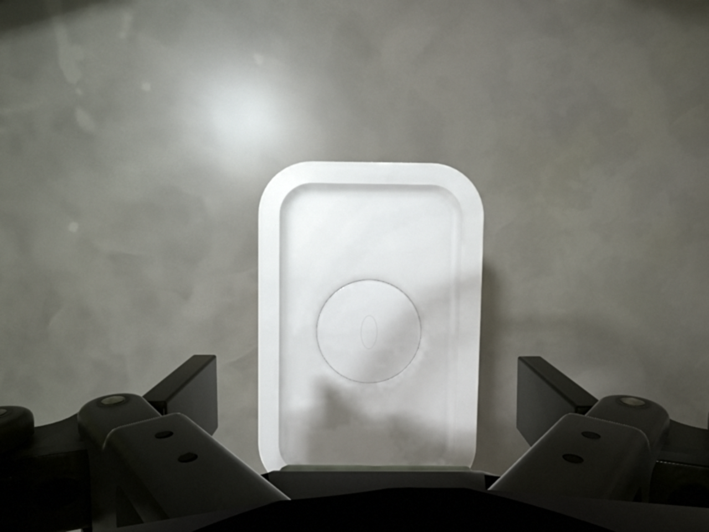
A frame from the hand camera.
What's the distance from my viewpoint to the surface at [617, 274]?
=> 38.0 cm
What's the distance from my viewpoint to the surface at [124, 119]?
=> 37.2 cm
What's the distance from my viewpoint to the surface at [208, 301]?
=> 38.2 cm
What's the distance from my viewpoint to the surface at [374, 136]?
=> 37.3 cm
